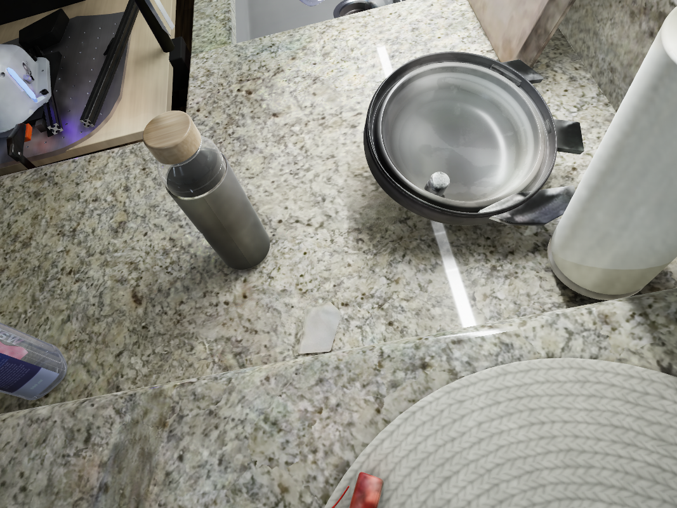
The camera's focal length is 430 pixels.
Between point <110, 72> and the dark grey bottle near <232, 227>, the one that comes first in depth is the dark grey bottle near <232, 227>.
The z-distance from the camera to point <292, 369> is 15.2 inches.
Ranking point <582, 261> and point <230, 116> by depth, the farther comes out as point <230, 116>.
Between point <196, 393> and point <262, 322>, the nearer to the camera turns out to be point <196, 393>.
In this image, the depth of point <146, 9> is roughly 33.9 inches.
